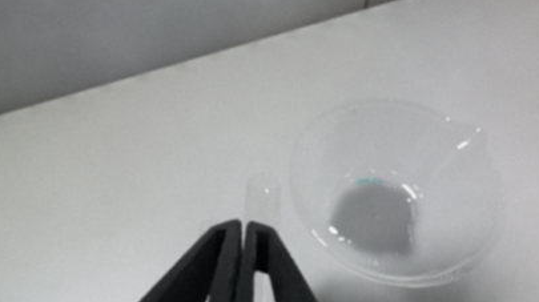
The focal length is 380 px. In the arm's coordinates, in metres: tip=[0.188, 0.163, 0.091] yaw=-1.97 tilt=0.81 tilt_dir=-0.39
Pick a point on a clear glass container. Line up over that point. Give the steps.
Clear glass container: pixel (373, 206)
Spot straight below the gripper: (254, 284)
Gap right in the picture ≈ 0.058 m
Gap up in the picture ≈ 0.042 m
Picture right, in the arm's axes = (cos(yaw), sin(yaw)) = (cos(-1.97), sin(-1.97)) = (-0.389, -0.921)
Picture up, in the arm's axes = (-sin(yaw), cos(yaw)) = (0.921, -0.389)
Move = gap right * picture right + gap up * picture up = 0.058 * (-0.389, -0.921) + 0.042 * (0.921, -0.389) = (0.016, -0.070) m
Target = tip + move = (0.188, 0.163) + (0.016, -0.070) = (0.204, 0.093) m
Distance to move = sqrt(0.016^2 + (-0.070)^2) = 0.072 m
Lined up before moving (within 0.02 m)? 0.072 >= 0.02, so no
